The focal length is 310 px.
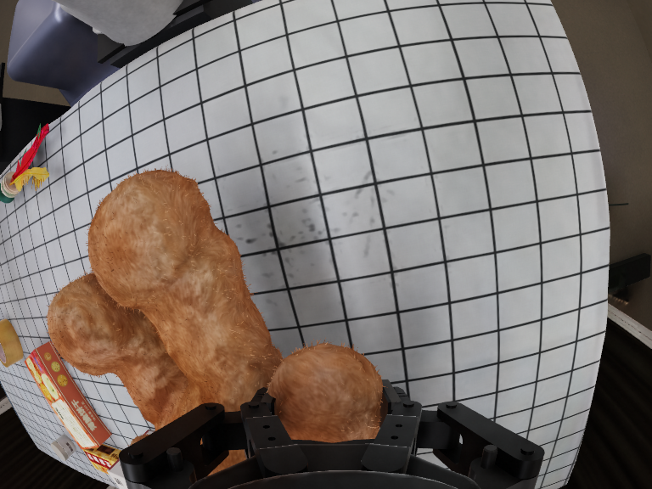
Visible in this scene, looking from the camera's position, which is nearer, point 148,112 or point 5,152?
point 148,112

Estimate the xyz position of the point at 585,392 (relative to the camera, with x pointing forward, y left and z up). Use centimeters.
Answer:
(25.4, -30.9, -17.7)

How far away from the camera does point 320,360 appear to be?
137 mm

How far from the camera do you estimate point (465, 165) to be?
0.784 feet

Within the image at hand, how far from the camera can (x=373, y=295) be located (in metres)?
0.273

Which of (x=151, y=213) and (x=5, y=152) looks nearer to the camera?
(x=151, y=213)

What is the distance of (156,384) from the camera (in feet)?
0.619

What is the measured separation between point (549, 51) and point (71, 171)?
557 millimetres

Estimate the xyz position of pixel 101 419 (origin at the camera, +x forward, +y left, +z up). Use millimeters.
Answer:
(397, 401, -313)

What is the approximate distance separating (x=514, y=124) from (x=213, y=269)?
26.1 centimetres

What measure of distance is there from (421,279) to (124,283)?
22.6 centimetres

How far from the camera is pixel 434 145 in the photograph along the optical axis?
9.46 inches

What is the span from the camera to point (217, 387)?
0.540 feet

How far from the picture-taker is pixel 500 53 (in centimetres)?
21.3

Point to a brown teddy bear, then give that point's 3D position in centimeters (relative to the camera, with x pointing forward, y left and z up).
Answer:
(167,319), at (16.6, 9.4, -4.5)

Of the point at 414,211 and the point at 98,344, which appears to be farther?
the point at 414,211

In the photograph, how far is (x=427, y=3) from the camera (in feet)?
0.702

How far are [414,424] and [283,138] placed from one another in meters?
0.236

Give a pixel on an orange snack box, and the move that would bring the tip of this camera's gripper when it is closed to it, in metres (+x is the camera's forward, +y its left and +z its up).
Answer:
(62,398), offset (0.188, 0.446, -0.173)
